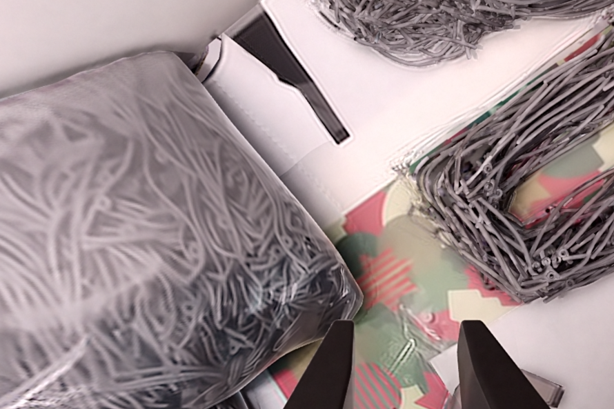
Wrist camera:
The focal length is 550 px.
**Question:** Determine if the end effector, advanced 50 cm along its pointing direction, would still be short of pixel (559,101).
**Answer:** No

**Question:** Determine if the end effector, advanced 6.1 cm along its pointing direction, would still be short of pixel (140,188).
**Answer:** Yes

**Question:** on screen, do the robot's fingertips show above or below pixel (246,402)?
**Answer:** Above

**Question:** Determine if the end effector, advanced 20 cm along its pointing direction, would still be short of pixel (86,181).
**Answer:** No

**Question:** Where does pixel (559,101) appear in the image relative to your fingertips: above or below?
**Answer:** Above

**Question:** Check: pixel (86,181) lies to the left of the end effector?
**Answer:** Yes

